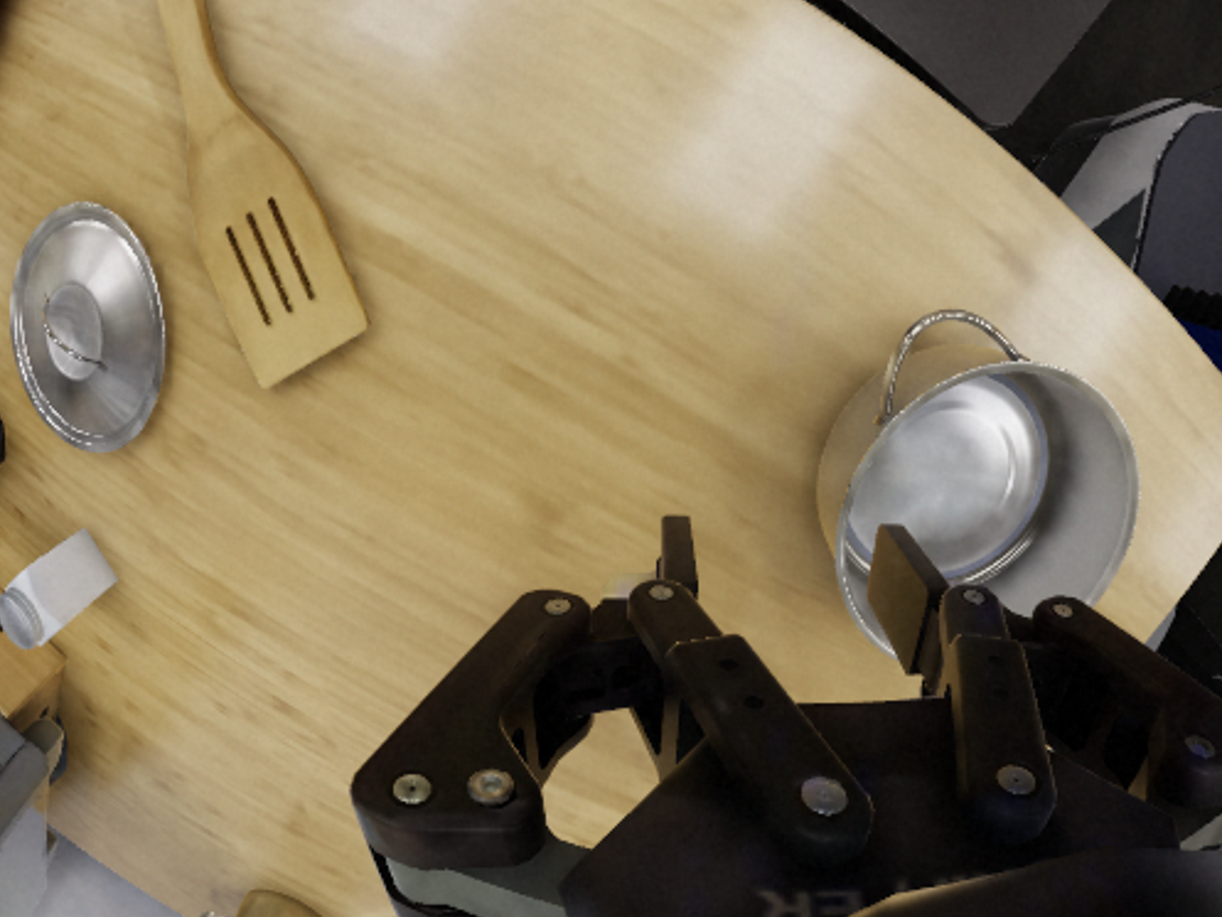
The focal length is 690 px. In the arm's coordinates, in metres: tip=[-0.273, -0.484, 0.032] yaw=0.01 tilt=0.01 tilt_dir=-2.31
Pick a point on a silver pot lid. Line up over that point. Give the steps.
Silver pot lid: at (97, 401)
Where the gripper would land: (742, 433)
Gap right in the image ≈ -0.304 m
Gap up in the image ≈ 0.009 m
Image right, in the arm's axes = (cos(yaw), sin(yaw)) = (cos(0.01), sin(0.01)) = (1.000, 0.010)
Image up, in the arm's axes = (-sin(yaw), cos(yaw)) = (-0.010, 1.000)
Move = gap right × image right + gap up × image up = -0.304 × (1.000, 0.010) + 0.009 × (-0.010, 1.000) = (-0.304, 0.006) m
Goal = tip + move = (-0.273, -0.484) + (-0.304, 0.006) = (-0.577, -0.478) m
Length of the move = √((-0.304)² + 0.006²) = 0.304 m
Lined up before the move (within 0.02 m)? 0.304 ≥ 0.02, so no
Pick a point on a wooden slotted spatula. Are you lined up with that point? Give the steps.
Wooden slotted spatula: at (239, 192)
Where the gripper would land: (742, 433)
Gap right in the image ≈ -0.203 m
Gap up in the image ≈ 0.095 m
Image right, in the arm's axes = (cos(yaw), sin(yaw)) = (cos(0.01), sin(0.01)) = (1.000, 0.010)
Image up, in the arm's axes = (-sin(yaw), cos(yaw)) = (-0.010, 1.000)
Move = gap right × image right + gap up × image up = -0.203 × (1.000, 0.010) + 0.095 × (-0.010, 1.000) = (-0.204, 0.093) m
Goal = tip + move = (-0.273, -0.484) + (-0.204, 0.093) = (-0.477, -0.391) m
Length of the move = √((-0.204)² + 0.093²) = 0.224 m
Lined up (within 0.02 m)? 0.224 ≥ 0.02, so no
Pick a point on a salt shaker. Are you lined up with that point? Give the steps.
Salt shaker: at (18, 610)
Where the gripper would land: (742, 433)
Gap right in the image ≈ -0.338 m
Gap up in the image ≈ -0.075 m
Image right, in the arm's axes = (cos(yaw), sin(yaw)) = (cos(0.01), sin(0.01)) = (1.000, 0.010)
Image up, in the arm's axes = (-sin(yaw), cos(yaw)) = (-0.010, 1.000)
Move = gap right × image right + gap up × image up = -0.338 × (1.000, 0.010) + (-0.075) × (-0.010, 1.000) = (-0.337, -0.078) m
Goal = tip + move = (-0.273, -0.484) + (-0.337, -0.078) = (-0.610, -0.562) m
Length of the move = √((-0.337)² + (-0.078)²) = 0.346 m
Lined up (within 0.02 m)? 0.346 ≥ 0.02, so no
